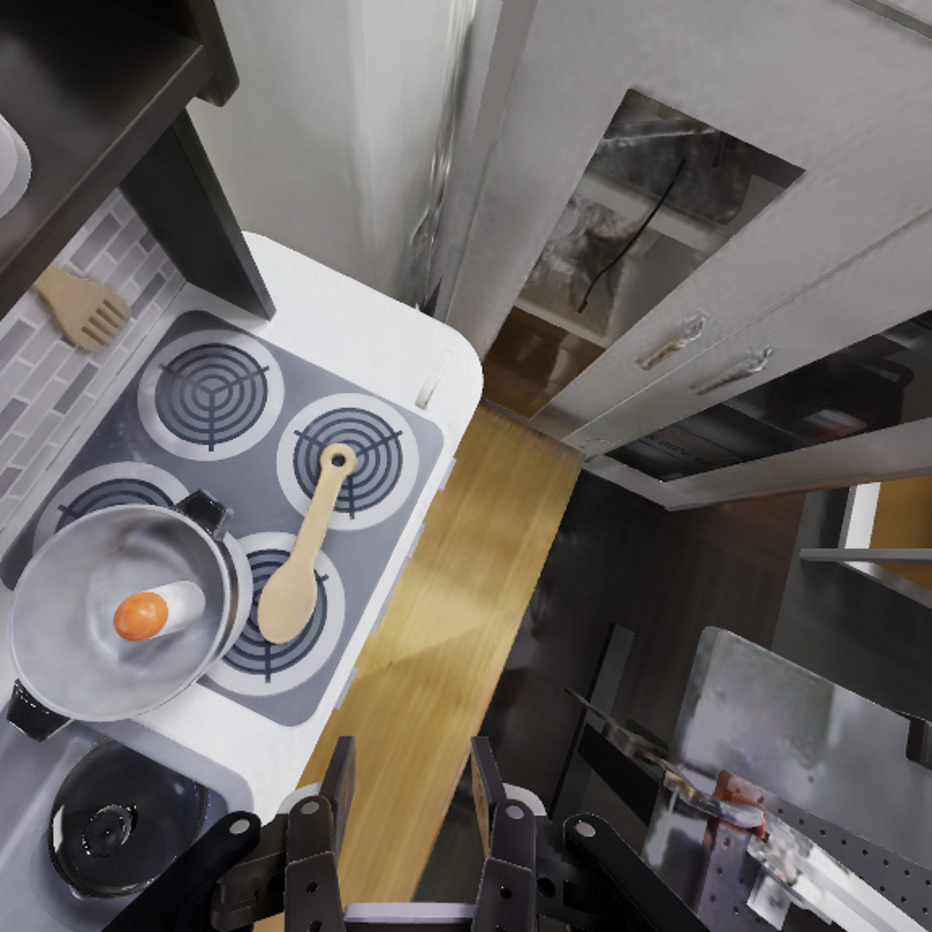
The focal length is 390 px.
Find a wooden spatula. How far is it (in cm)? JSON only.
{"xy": [73, 303], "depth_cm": 25.5}
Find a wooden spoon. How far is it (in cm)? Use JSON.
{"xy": [279, 625], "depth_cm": 28.6}
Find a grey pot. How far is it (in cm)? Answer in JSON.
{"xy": [60, 644], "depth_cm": 25.0}
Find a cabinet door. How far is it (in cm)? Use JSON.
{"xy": [824, 368], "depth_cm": 56.6}
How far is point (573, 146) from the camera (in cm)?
44.4
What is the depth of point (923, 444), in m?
0.61
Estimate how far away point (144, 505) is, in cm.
24.5
